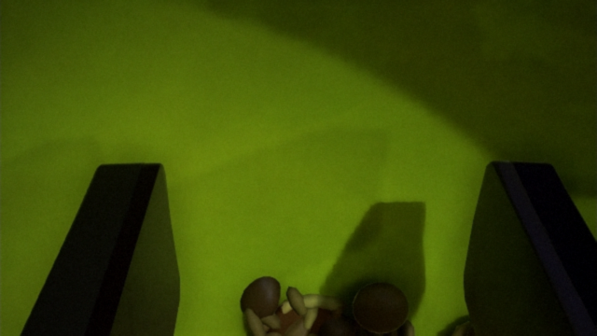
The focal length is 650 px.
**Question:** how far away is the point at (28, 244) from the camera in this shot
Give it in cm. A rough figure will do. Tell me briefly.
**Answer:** About 9 centimetres.

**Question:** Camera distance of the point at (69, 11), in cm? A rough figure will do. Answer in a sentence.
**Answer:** I'd estimate 7 centimetres.

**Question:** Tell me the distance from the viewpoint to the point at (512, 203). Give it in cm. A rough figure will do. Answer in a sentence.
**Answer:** I'd estimate 6 centimetres.

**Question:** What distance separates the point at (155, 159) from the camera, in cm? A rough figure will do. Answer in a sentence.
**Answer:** Its depth is about 9 centimetres.

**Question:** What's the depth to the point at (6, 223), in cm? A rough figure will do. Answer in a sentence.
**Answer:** I'd say 9 centimetres.

